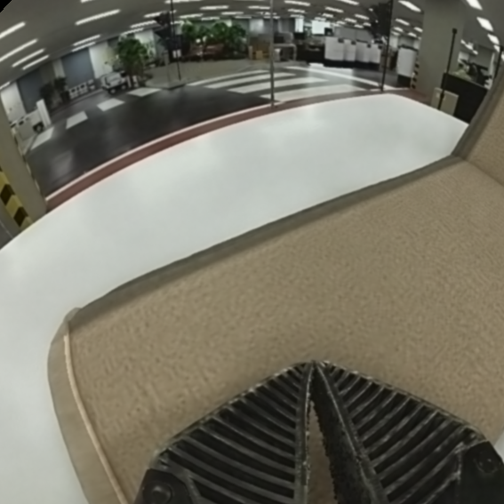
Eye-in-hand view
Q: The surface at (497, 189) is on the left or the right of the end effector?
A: right
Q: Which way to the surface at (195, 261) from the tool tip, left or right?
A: left
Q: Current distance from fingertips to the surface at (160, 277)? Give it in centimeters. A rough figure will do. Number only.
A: 9
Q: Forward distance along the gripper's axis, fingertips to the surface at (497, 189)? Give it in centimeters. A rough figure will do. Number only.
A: 14
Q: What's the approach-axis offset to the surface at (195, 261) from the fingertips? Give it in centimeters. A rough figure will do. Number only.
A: 6
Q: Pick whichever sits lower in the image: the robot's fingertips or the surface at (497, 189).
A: the robot's fingertips
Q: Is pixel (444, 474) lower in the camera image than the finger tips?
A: yes
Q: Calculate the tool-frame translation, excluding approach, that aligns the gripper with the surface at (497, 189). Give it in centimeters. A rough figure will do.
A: 22 to the right, 8 up
